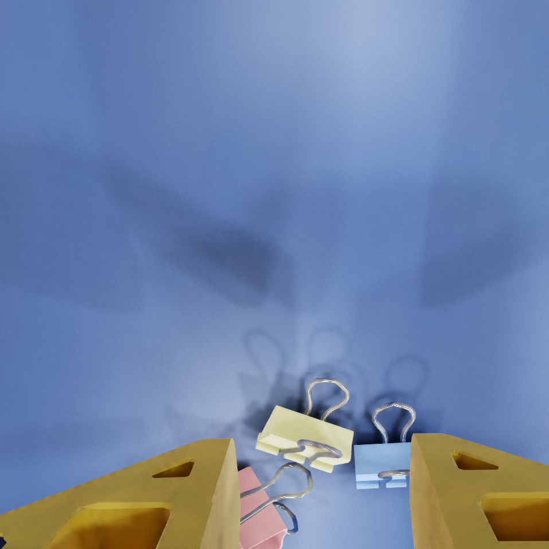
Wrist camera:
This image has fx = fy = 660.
From the wrist cam's viewpoint, getting the tool on the pink binder clip located at 268,527 means going down.
Along the tool axis, the yellow binder clip located at 302,441 sits beyond the tool tip by 0.8 cm.
Depth aside, aligning with the spot at pixel 400,185 needs a move of 1.1 cm to the right and 3.4 cm up.
Relative to the jaws, the side-to-side position of the yellow binder clip located at 302,441 is 0.3 cm to the left.
